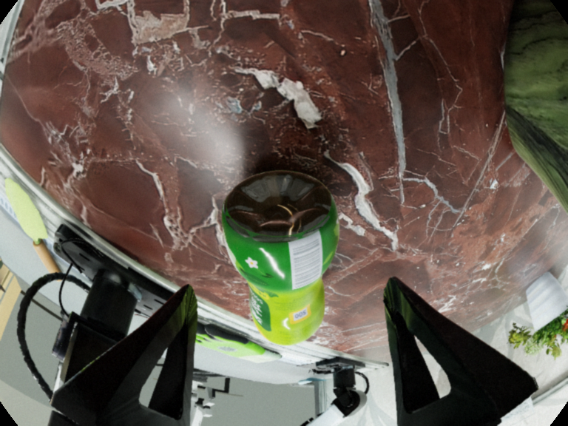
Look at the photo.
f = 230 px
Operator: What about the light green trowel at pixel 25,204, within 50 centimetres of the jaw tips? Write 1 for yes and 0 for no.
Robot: 1
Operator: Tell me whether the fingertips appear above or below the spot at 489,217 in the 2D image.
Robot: below
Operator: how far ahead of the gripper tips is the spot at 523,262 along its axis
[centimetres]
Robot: 9.1
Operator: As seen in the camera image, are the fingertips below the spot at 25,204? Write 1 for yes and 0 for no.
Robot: 1
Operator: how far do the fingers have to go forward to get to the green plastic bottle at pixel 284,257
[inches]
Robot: 0.5
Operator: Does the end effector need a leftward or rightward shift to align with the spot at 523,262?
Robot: right
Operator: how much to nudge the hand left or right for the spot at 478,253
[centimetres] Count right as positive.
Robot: 23.9
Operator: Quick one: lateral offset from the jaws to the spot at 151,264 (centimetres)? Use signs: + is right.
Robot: -14.8
